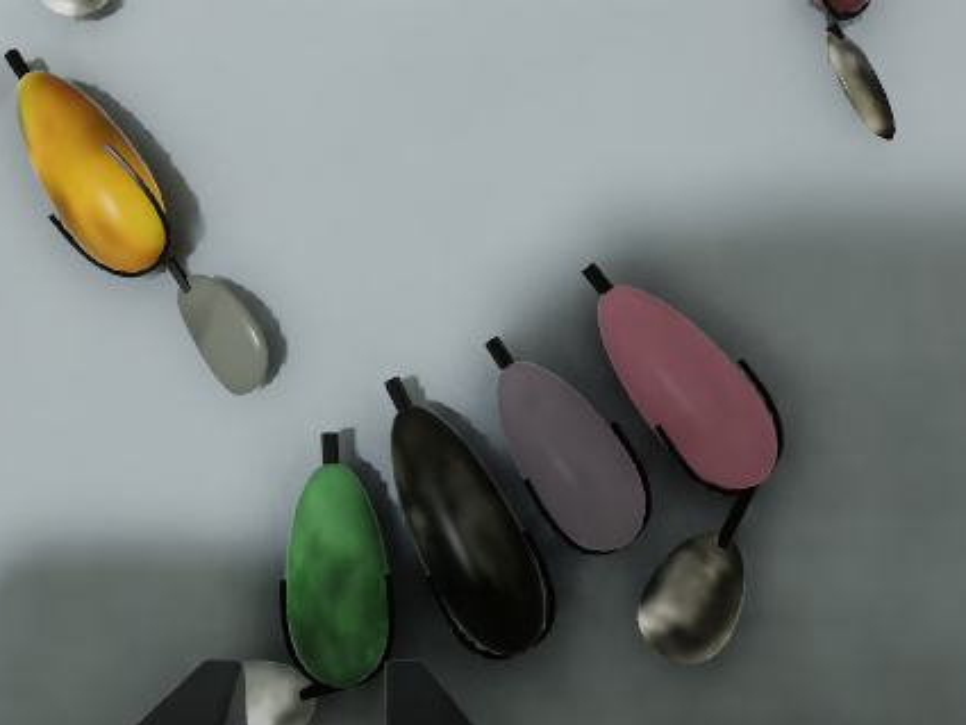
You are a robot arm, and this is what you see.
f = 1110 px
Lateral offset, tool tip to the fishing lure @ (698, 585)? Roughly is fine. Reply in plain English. Best guess: 2 inches to the right.
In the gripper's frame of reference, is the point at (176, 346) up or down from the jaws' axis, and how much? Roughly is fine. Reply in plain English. You'd move 1 inch up.
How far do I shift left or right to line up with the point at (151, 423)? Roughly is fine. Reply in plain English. Looks like 1 inch to the left.
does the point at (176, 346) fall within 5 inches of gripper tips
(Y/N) Y
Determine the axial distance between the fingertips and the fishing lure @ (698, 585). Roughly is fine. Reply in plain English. 1 inch.
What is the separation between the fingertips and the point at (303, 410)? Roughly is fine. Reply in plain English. About 2 inches from the point at (303, 410).
